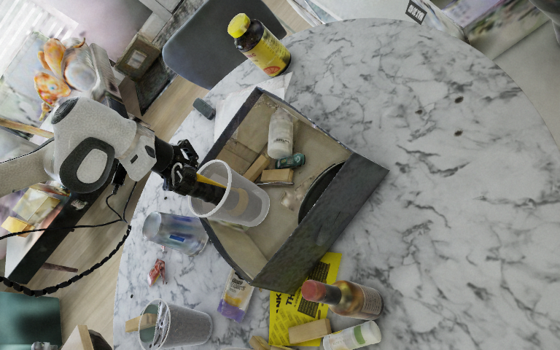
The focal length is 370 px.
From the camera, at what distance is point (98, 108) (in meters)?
0.708

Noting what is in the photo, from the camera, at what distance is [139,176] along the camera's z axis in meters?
0.755

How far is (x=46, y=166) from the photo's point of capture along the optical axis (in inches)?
29.06

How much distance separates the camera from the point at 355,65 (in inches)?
30.85

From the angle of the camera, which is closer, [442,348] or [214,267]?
[442,348]

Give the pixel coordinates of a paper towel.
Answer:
(269, 84)

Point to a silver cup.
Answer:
[169,227]

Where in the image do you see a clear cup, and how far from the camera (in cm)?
(242, 208), 71.8 cm

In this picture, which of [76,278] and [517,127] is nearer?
[517,127]

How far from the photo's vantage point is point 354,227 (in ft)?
2.135

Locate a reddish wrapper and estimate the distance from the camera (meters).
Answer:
(150, 277), 0.937 meters

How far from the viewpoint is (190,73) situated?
1.448m

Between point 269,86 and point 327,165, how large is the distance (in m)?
0.312

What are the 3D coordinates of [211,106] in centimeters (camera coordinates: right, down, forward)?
(-19.9, -19.9, 106.6)

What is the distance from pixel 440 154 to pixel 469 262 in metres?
0.177

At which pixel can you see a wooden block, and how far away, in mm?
[306,328], 618 mm

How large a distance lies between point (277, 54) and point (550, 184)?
61.0cm

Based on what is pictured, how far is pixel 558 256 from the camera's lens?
18.28 inches

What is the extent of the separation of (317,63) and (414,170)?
37.3 cm

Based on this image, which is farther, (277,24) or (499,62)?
(277,24)

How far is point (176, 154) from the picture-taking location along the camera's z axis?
2.859 ft

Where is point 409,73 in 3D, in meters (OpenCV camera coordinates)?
(0.244, -0.191, 0.695)

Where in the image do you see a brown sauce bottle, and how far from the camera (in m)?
[356,301], 0.500 m
